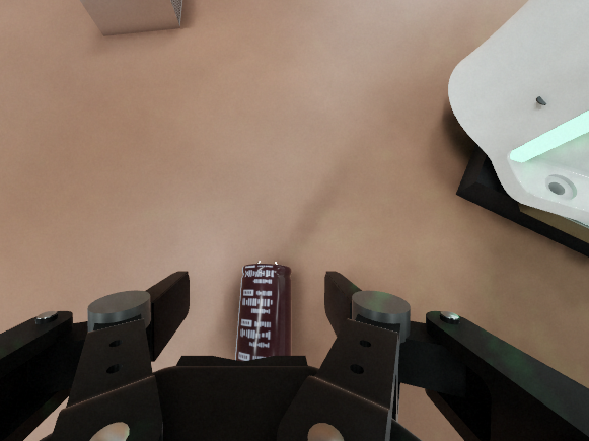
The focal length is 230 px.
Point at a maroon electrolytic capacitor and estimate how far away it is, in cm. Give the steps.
Pixel: (263, 307)
Endpoints: (239, 310), (291, 310)
Size in pixels = 291 − 239 = 52 px
Physical size ≈ 3.1 cm
Distance = focal length × physical size / size in pixels = 230 × 3.1 / 52 = 13.7 cm
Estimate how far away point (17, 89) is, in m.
0.253
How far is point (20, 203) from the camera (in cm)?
19.7
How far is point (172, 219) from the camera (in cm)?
18.5
